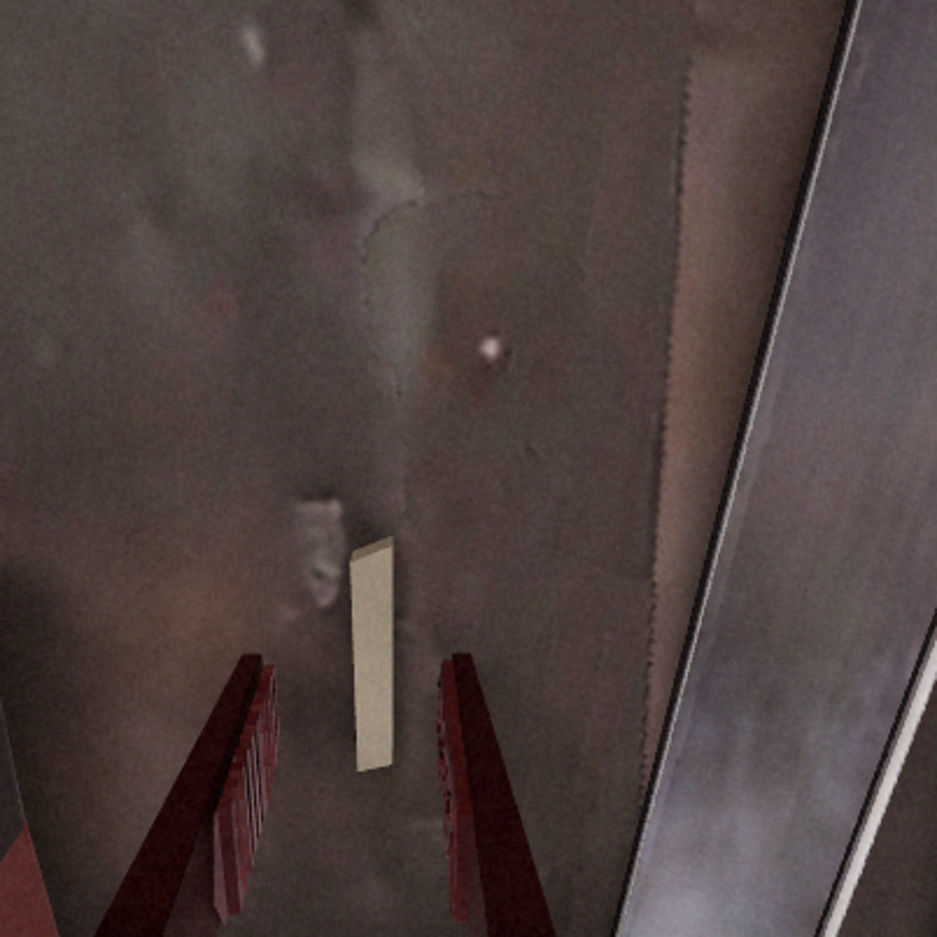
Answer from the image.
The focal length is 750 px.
**Question:** To get the tool pointing straight at the surface at (889, 173), which way do I go and by how much in m? Digits only. Use signs: + is right and down.
**Answer:** [+0.088, -0.097]

**Question:** Lateral offset, tool tip to the surface at (898, 31) in m? Digits only. Use signs: + is right.
**Answer:** +0.087

**Question:** What vertical jog, in the gripper's frame, puts the fingertips in line with the surface at (898, 31) in m? Digits only. Count down as positive.
**Answer:** -0.118

